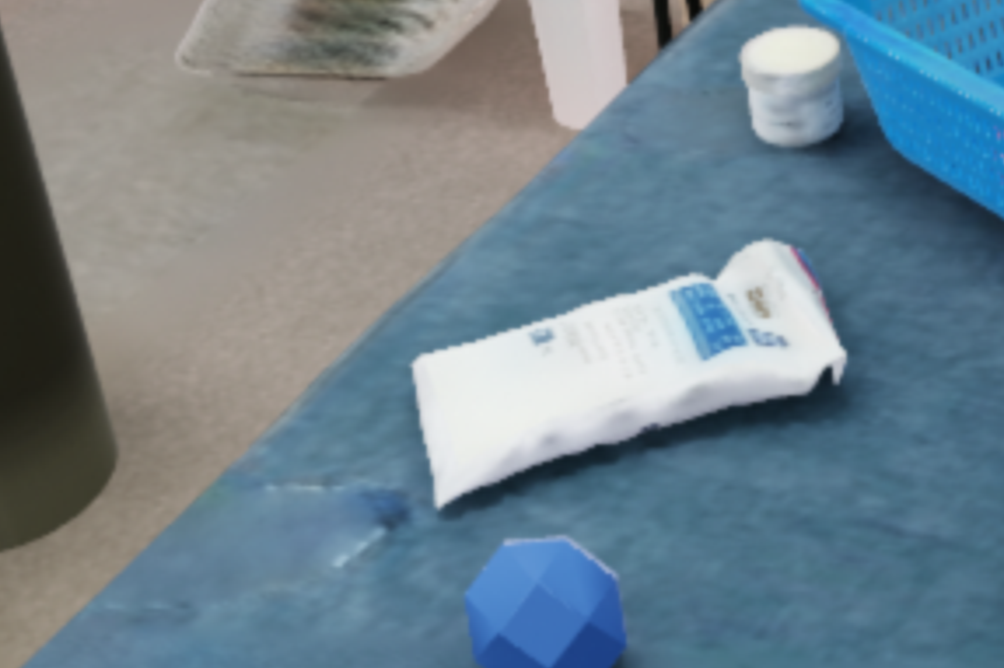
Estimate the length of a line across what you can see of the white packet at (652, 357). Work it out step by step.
Real span: about 20.1 cm
Endpoints: (423, 428), (825, 304)
Span in pixels = sqrt((825 - 423)^2 + (428 - 304)^2) = 421 px
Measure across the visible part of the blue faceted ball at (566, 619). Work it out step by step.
Real span: about 6.2 cm
Endpoints: (469, 619), (622, 619)
Span in pixels = 622 - 469 = 153 px
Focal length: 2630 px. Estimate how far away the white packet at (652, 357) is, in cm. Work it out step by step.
Depth = focal length * real span / span in pixels = 2630 * 20.1 / 421 = 125.6 cm
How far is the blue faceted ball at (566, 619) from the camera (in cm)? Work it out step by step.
Depth = focal length * real span / span in pixels = 2630 * 6.2 / 153 = 106.6 cm
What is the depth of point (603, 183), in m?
1.446
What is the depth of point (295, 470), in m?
1.278
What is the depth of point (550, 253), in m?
1.396
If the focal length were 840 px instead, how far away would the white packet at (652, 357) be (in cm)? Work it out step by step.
Depth = focal length * real span / span in pixels = 840 * 20.1 / 421 = 40.1 cm
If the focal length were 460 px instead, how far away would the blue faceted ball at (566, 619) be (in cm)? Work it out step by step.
Depth = focal length * real span / span in pixels = 460 * 6.2 / 153 = 18.6 cm
